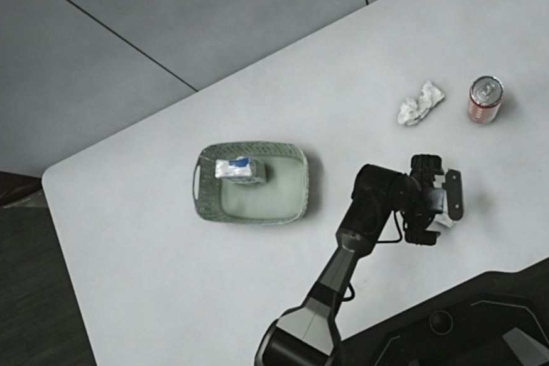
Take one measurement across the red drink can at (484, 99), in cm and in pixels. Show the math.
Real size ≈ 5.5 cm
Edges: (468, 94), (499, 104)
Size in the image = √((499 − 468)² + (104 − 94)²) = 33 px
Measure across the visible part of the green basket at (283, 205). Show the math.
Real size ≈ 16.7 cm
Edges: (250, 140), (250, 225)
Size in the image = 225 − 140 = 85 px
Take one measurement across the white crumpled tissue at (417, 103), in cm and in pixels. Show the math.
Real size ≈ 10.1 cm
Edges: (398, 122), (435, 87)
Size in the image = √((435 − 398)² + (122 − 87)²) = 51 px
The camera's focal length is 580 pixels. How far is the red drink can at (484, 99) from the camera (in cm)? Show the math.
Depth = focal length × real size / size in the image = 580 × 5.5 / 33 = 96.7 cm
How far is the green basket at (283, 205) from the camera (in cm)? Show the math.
Depth = focal length × real size / size in the image = 580 × 16.7 / 85 = 114.0 cm
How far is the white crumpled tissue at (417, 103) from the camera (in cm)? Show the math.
Depth = focal length × real size / size in the image = 580 × 10.1 / 51 = 114.9 cm
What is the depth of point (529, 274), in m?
1.724
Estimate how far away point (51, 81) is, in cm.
94.7
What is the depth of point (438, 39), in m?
1.167
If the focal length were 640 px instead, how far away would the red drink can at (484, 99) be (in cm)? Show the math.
Depth = focal length × real size / size in the image = 640 × 5.5 / 33 = 106.7 cm
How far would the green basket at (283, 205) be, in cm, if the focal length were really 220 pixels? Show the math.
Depth = focal length × real size / size in the image = 220 × 16.7 / 85 = 43.2 cm
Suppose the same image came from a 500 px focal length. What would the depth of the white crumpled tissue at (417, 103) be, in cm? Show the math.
Depth = focal length × real size / size in the image = 500 × 10.1 / 51 = 99.0 cm
